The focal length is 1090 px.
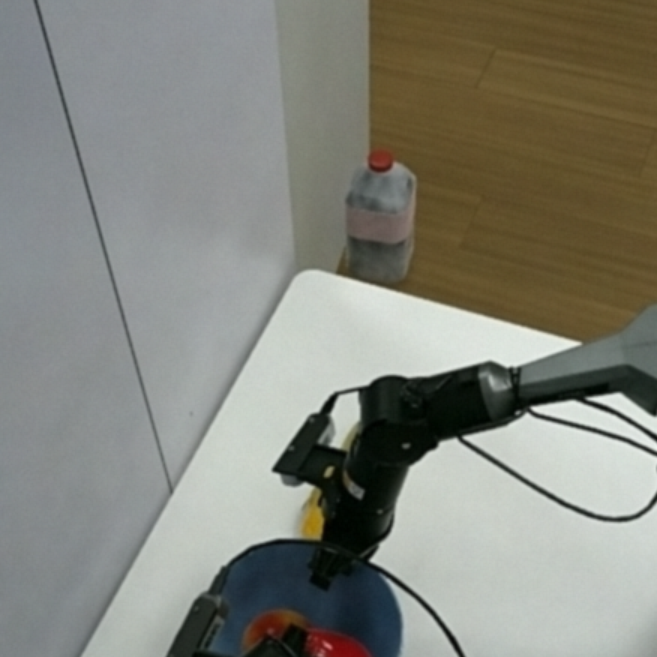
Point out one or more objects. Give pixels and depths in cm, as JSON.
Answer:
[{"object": "bottle", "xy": [381, 180], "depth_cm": 231.7}]

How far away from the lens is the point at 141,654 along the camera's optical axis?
1170 mm

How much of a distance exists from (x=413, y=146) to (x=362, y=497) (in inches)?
76.20

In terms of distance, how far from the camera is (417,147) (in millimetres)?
2796

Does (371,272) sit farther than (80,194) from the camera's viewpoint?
Yes

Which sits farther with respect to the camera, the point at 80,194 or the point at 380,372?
the point at 380,372

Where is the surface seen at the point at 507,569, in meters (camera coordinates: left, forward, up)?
(-0.203, 1.222, -0.272)

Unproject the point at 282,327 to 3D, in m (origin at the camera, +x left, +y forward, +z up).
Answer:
(0.061, 1.460, 0.000)

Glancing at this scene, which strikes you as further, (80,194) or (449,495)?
(449,495)

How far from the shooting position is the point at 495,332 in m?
1.442

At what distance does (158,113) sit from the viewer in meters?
1.022

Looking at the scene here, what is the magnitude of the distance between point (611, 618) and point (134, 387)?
573 mm

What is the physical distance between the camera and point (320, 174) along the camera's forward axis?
2.196 meters

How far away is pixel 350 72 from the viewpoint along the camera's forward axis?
2315 mm

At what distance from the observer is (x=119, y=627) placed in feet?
3.907

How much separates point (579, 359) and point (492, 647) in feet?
1.414

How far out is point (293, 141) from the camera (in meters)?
1.936

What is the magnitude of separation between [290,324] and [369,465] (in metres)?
0.543
